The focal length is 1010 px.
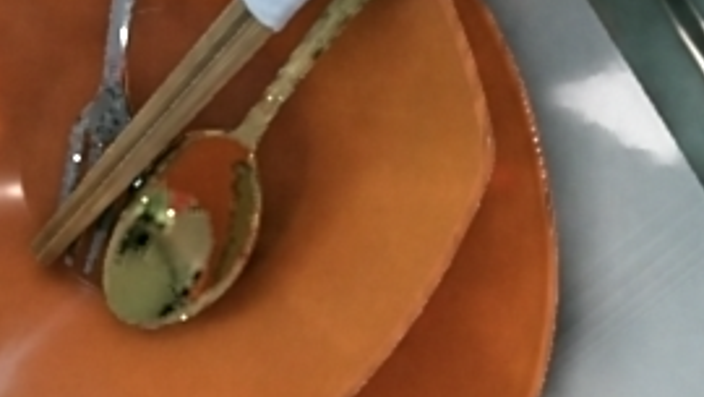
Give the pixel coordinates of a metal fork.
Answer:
[87,124]

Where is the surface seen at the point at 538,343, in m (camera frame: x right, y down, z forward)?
(0.051, 0.039, 0.269)

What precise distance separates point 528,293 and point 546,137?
49 millimetres

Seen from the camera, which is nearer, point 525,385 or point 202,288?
point 525,385

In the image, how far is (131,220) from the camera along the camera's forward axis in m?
0.300

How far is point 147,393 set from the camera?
10.98 inches

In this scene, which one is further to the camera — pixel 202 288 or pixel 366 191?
pixel 202 288

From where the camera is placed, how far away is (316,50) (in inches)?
10.03

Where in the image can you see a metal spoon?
[191,252]

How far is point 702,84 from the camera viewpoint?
28.2 cm

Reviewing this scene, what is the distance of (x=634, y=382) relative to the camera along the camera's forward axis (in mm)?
280

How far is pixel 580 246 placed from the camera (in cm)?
28.8

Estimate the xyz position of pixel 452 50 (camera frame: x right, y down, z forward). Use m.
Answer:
(0.024, -0.035, 0.239)

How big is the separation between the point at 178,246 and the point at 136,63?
59 millimetres

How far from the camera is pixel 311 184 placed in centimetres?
29.4

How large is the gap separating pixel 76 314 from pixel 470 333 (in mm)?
116

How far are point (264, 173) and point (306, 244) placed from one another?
0.096 feet

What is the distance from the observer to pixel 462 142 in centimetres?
23.6
